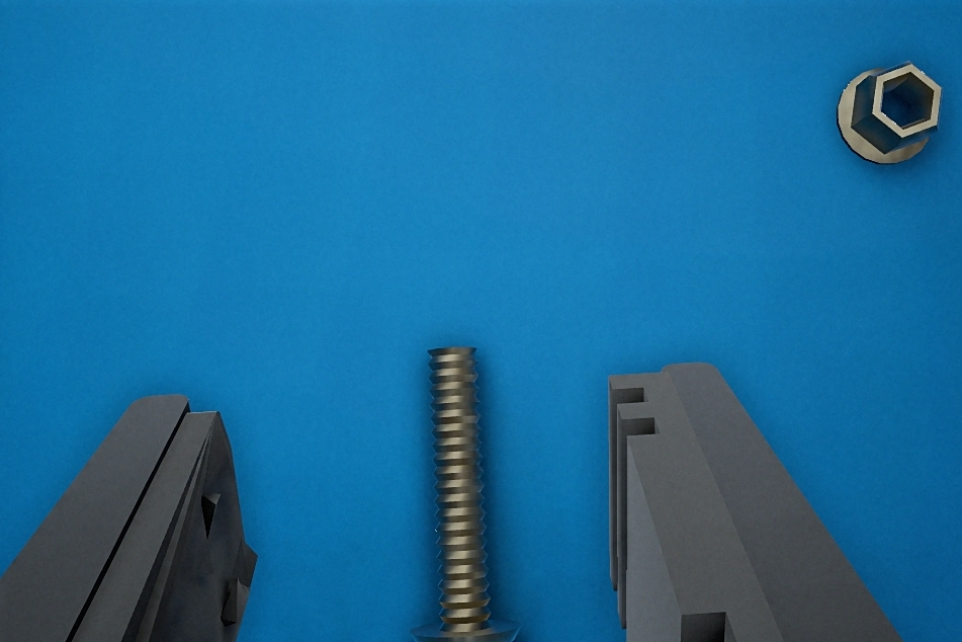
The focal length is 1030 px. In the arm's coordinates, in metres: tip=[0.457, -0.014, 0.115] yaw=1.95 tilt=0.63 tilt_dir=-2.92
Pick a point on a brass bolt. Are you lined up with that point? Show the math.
Brass bolt: pixel (445, 390)
Spot straight below the gripper: (418, 504)
Gap right in the picture: about 0.003 m
Gap up in the picture: about 0.010 m
Picture right, in the arm's axes = (cos(yaw), sin(yaw)) = (cos(1.95), sin(1.95)) = (-0.370, 0.929)
Picture up, in the arm's axes = (-sin(yaw), cos(yaw)) = (-0.929, -0.370)
Move = gap right * picture right + gap up * picture up = 0.003 * (-0.370, 0.929) + 0.010 * (-0.929, -0.370) = (-0.010, -0.001) m
Goal = tip + move = (0.457, -0.014) + (-0.010, -0.001) = (0.447, -0.015) m
Distance to move = sqrt((-0.010)^2 + (-0.001)^2) = 0.010 m
Lined up (within 0.02 m)? 0.010 < 0.02, so yes
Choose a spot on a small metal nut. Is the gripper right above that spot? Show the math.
Small metal nut: pixel (858, 98)
Spot straight below the gripper: (418, 504)
Gap right in the picture: about 0.045 m
Gap up in the picture: about 0.036 m
Picture right, in the arm's axes = (cos(yaw), sin(yaw)) = (cos(1.95), sin(1.95)) = (-0.370, 0.929)
Picture up, in the arm's axes = (-sin(yaw), cos(yaw)) = (-0.929, -0.370)
Move = gap right * picture right + gap up * picture up = 0.045 * (-0.370, 0.929) + 0.036 * (-0.929, -0.370) = (-0.050, 0.028) m
Goal = tip + move = (0.457, -0.014) + (-0.050, 0.028) = (0.407, 0.014) m
Distance to move = sqrt((-0.050)^2 + 0.028^2) = 0.057 m
Lined up (within 0.02 m)? 0.057 >= 0.02, so no
